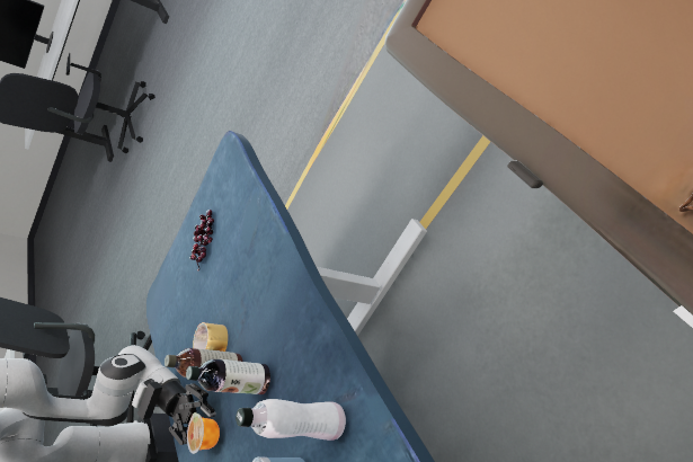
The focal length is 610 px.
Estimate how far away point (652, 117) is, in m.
0.731
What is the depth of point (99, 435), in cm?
172.2
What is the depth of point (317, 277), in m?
1.322
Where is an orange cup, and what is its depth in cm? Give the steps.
Pixel: (209, 436)
Opposite edges: (196, 452), (207, 419)
Size in pixels = √((207 - 196)² + (452 - 419)²) = 35 px
Physical size ≈ 7.8 cm
Distance from the camera = focal length × physical size / size in pixels = 610 × 7.8 / 35 = 135.9 cm
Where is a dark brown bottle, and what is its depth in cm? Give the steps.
Pixel: (230, 376)
Opposite edges: (199, 374), (270, 378)
Size in pixels = √((270 - 199)² + (378 - 374)²) = 71 px
Physical size ≈ 15.8 cm
Distance from the camera = focal length × physical size / size in pixels = 610 × 15.8 / 71 = 135.7 cm
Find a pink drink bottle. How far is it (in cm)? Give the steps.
Pixel: (267, 421)
Opposite edges: (298, 435), (299, 403)
Size in pixels = √((299 - 298)² + (435 - 403)²) = 32 px
Physical size ≈ 5.4 cm
Distance from the camera = focal length × physical size / size in pixels = 610 × 5.4 / 32 = 102.9 cm
